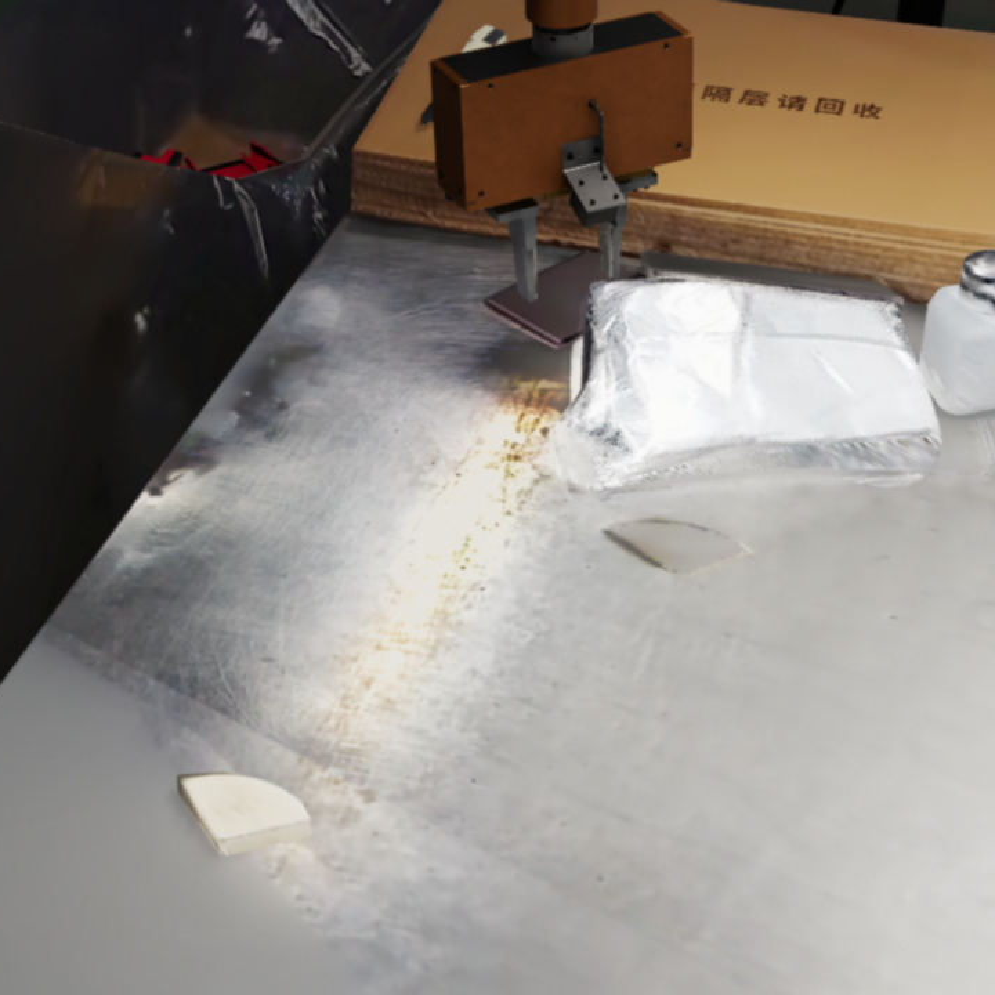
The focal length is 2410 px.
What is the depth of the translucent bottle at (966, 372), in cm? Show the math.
Real size: about 7.0 cm
Opposite edges: (959, 414), (977, 312)
Size in pixels = sqrt((977 - 959)^2 + (414 - 312)^2) = 104 px
Distance from the camera = focal length * real size / size in pixels = 2410 * 7.0 / 104 = 162.2 cm
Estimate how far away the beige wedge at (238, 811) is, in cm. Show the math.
Real size: about 5.7 cm
Opposite edges: (193, 815), (305, 807)
Size in pixels = sqrt((305 - 193)^2 + (815 - 807)^2) = 112 px
Distance from the camera = focal length * real size / size in pixels = 2410 * 5.7 / 112 = 122.7 cm
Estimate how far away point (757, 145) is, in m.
1.740
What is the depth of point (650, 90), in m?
1.466
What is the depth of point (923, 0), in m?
2.139
